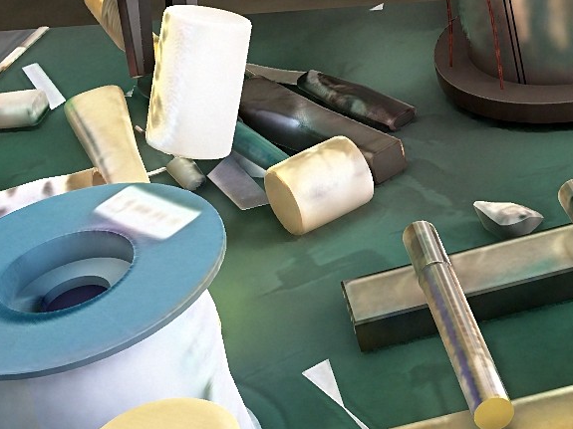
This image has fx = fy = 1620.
[INFO] farther from camera (the large white mallet at column 192, row 82 vs the long cream bar at column 93, row 109): The long cream bar
[INFO] more remote of the small mallet at column 317, row 170 and pixel column 289, row 62: Pixel column 289, row 62
[INFO] distance between the dark handled knife at column 374, row 107 and the large white mallet at column 192, row 82: 21.2 cm
[INFO] the dark handled knife at column 374, row 107 depth from viewpoint: 112.9 cm
[INFO] distance from camera to pixel column 560, row 12: 103.8 cm
